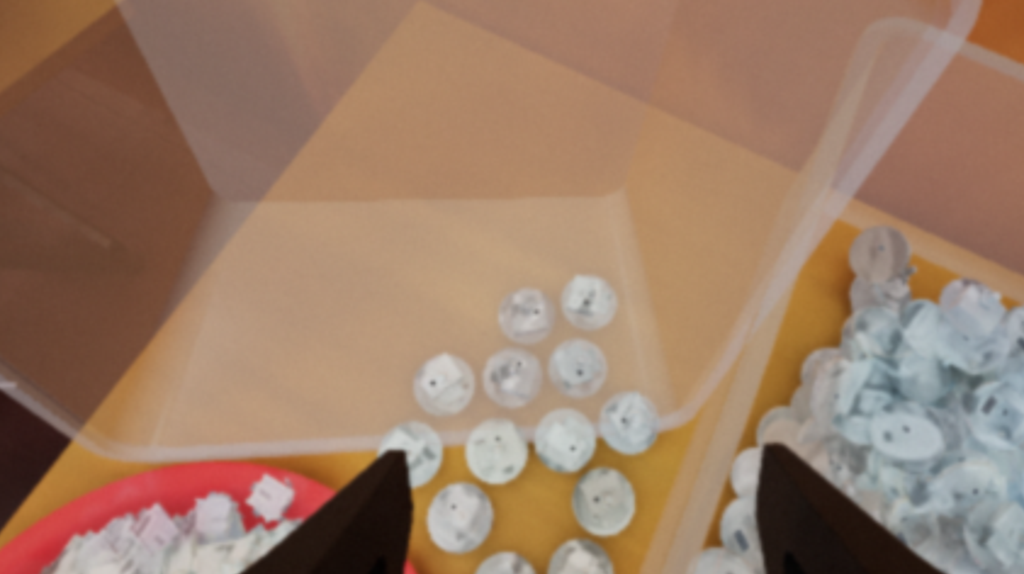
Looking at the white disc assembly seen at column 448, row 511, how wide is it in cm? 3.3 cm
